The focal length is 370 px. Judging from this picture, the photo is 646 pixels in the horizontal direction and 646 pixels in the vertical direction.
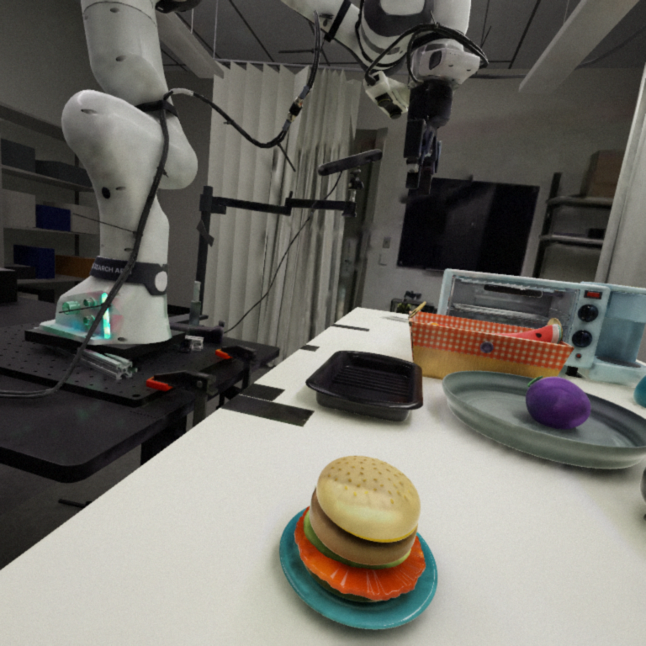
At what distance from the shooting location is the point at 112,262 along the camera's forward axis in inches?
24.15

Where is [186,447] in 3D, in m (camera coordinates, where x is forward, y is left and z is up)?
(0.351, 0.130, -0.118)

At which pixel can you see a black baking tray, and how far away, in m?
[378,390], 0.565 m

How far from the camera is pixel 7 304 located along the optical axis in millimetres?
1008

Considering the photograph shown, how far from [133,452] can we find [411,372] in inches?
61.45

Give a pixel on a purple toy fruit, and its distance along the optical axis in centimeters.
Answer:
(561, 408), 47.1 centimeters

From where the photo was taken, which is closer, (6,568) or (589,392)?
(6,568)

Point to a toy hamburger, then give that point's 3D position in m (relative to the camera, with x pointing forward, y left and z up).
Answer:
(339,550), at (0.202, -0.009, -0.124)

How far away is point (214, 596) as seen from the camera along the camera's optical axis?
0.673 ft

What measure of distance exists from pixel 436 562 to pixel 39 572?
0.787 ft

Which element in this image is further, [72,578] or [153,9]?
[153,9]

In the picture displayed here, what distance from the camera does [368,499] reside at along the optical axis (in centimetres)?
20.1

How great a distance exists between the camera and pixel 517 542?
27.6 cm

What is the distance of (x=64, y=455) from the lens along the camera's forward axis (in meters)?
0.388

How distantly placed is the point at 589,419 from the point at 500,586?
16.05 inches

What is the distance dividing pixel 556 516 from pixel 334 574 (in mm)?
223

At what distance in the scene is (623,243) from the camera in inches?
74.79

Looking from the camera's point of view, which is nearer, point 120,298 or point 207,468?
point 207,468

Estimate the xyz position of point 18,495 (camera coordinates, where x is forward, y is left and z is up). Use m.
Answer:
(1.344, 1.105, -0.628)

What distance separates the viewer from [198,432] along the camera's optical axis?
1.251 feet
